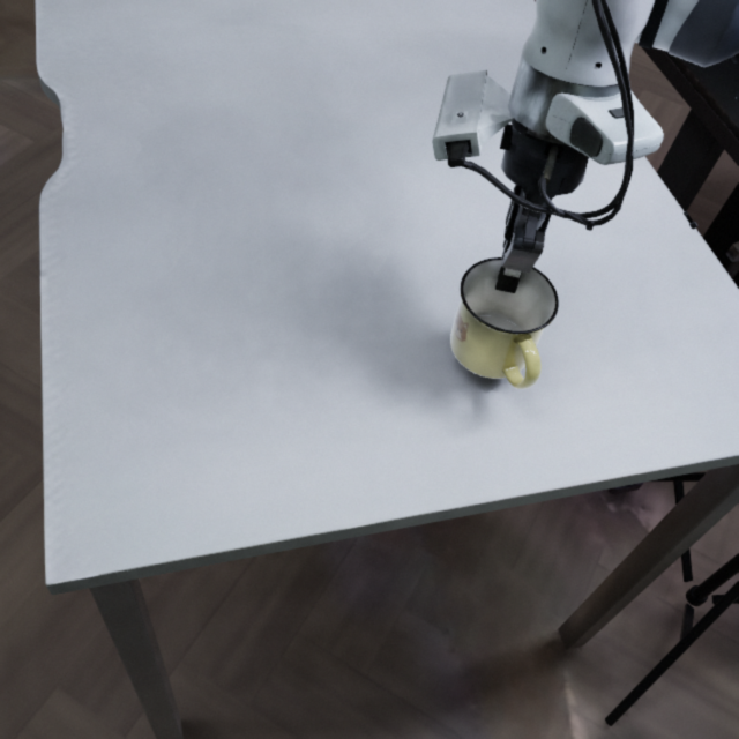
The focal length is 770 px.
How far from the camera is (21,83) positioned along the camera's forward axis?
215.5 centimetres

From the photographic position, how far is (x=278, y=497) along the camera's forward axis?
0.70 meters

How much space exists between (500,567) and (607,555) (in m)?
0.23

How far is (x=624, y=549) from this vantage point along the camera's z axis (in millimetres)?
1536

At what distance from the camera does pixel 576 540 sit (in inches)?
60.34

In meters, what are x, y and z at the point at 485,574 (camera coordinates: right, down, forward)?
(0.221, 0.390, 1.465)

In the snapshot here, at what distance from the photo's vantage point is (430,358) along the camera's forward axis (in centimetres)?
81.7

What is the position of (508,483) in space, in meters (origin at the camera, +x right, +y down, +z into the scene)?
(0.133, 0.109, 0.737)

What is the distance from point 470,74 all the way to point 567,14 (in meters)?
0.14

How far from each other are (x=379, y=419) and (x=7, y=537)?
944mm

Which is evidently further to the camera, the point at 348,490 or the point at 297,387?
the point at 297,387

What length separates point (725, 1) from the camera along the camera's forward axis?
59.5 centimetres

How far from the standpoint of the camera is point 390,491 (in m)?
0.72

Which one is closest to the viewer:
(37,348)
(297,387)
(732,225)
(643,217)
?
(297,387)

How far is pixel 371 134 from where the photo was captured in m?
1.04

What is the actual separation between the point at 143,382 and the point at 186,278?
14.4 cm

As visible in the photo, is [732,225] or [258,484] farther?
[732,225]

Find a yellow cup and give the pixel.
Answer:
[505, 345]
